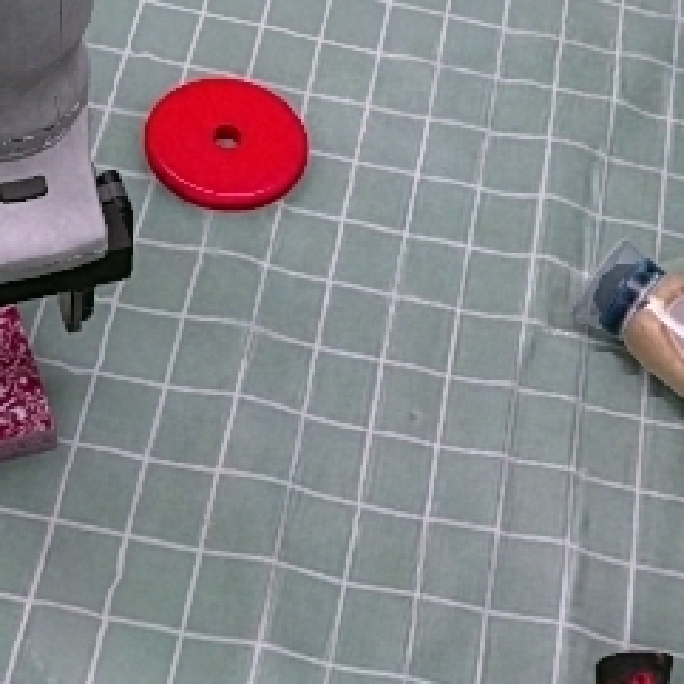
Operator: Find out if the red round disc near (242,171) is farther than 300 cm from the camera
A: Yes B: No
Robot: B: No
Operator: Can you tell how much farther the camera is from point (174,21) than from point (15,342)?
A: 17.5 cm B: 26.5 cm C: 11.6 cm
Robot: A: 17.5 cm
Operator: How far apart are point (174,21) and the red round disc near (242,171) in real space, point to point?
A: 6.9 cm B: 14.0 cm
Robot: B: 14.0 cm
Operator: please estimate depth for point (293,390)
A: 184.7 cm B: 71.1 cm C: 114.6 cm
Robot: C: 114.6 cm
